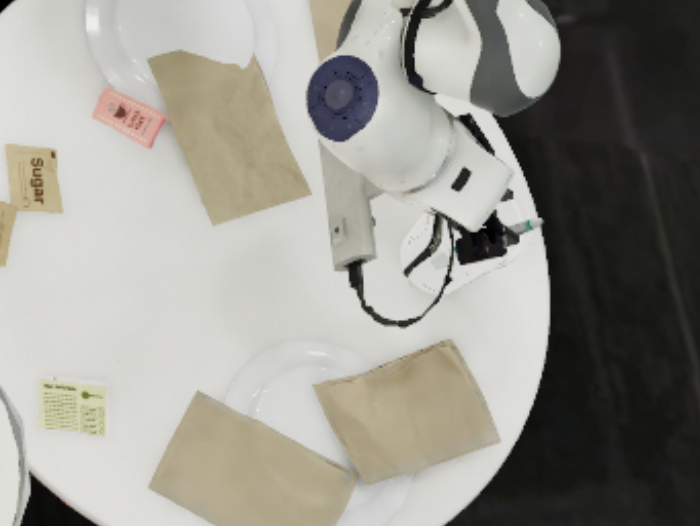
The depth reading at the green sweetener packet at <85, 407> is 4.33 metres.
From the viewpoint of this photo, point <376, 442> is 4.41 metres away.
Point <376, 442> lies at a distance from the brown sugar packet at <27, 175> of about 0.39 metres.
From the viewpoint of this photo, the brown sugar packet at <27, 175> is 4.38 metres away.
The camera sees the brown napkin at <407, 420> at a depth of 4.44 metres.
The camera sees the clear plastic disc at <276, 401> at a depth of 4.39 metres.
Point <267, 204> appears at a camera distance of 4.47 metres.
